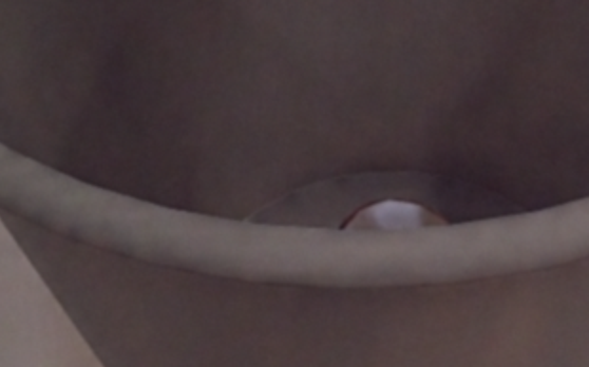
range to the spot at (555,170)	13.6 centimeters
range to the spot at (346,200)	14.8 centimeters
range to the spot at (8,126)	9.7 centimeters
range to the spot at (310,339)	6.5 centimeters
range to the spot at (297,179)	14.8 centimeters
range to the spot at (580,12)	11.8 centimeters
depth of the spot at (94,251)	6.4 centimeters
